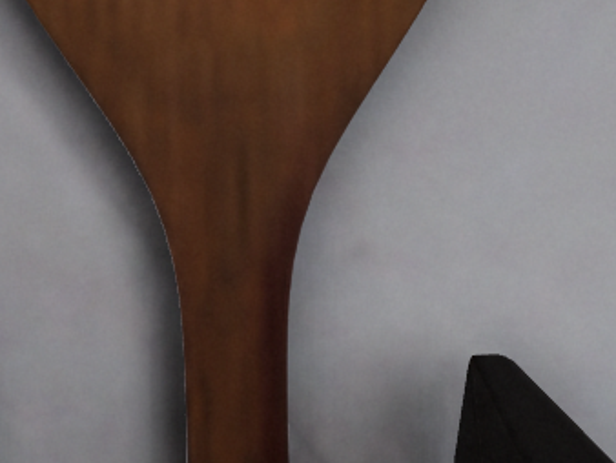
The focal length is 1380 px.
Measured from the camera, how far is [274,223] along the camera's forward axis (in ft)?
0.361

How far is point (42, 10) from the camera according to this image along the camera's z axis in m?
0.107

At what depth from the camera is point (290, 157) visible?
0.109 metres

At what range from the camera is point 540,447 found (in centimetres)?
9.4

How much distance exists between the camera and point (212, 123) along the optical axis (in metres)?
0.108

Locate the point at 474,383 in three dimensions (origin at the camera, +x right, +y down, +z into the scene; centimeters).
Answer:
(1.3, 1.2, 11.0)

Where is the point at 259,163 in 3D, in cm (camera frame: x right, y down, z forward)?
(-0.4, -0.5, 10.9)

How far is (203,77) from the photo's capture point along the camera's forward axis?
0.354 feet

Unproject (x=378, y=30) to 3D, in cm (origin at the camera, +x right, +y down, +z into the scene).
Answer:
(0.6, -1.6, 10.8)

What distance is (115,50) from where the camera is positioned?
0.107m

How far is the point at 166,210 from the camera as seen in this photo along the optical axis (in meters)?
0.110

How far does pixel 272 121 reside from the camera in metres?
0.109
